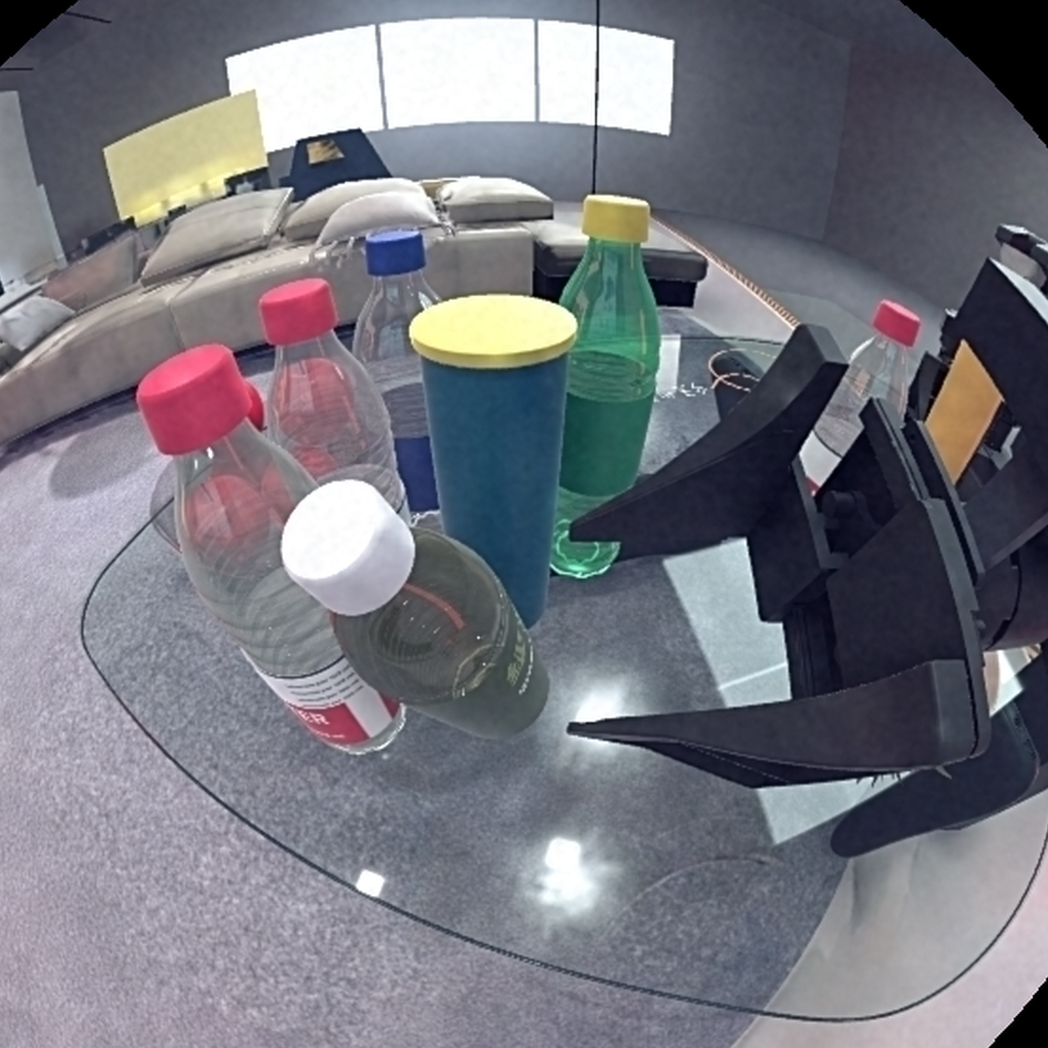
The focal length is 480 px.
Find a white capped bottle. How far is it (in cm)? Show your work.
Location: (497, 685)
Opposite edges: (398, 702), (504, 589)
Size in pixels = √((504 − 398)² + (702 − 589)²) = 155 px
True size ≈ 5.6 cm
Depth = focal length × true size ÷ size in pixels = 480 × 5.6 ÷ 155 = 17.3 cm
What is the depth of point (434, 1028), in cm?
38.2
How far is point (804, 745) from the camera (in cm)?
9.2
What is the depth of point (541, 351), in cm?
16.6
